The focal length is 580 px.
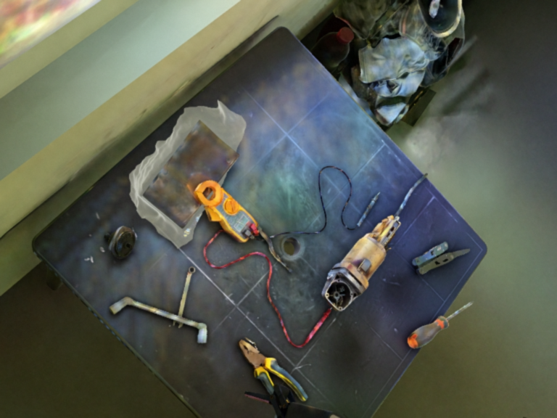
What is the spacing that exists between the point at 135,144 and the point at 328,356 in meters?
0.66

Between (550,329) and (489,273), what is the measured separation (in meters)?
0.36

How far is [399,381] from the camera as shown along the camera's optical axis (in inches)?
82.76

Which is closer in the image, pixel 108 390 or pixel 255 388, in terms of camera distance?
pixel 255 388

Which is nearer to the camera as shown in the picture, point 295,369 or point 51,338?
point 295,369

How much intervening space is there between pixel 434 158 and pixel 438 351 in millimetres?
766

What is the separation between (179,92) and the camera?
1280 millimetres

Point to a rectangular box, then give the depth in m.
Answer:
(176, 189), 1.162 m

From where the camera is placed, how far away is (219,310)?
118.8 centimetres

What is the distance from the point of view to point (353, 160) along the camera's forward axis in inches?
54.26

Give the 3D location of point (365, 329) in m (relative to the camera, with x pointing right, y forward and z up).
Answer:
(0.192, 1.292, -0.266)

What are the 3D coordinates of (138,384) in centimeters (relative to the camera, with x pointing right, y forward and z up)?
(-43.0, 179.3, -54.1)

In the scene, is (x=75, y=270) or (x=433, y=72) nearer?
(x=75, y=270)

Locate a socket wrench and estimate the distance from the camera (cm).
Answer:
[125, 300], 111.4 cm

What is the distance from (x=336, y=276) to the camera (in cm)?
124.0

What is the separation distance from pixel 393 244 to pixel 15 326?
112.8cm

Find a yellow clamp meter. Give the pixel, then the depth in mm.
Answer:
(217,205), 1185 mm

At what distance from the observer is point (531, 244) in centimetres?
245.4

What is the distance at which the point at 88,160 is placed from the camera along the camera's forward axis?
3.752 feet

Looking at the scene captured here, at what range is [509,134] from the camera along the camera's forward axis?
254.7cm
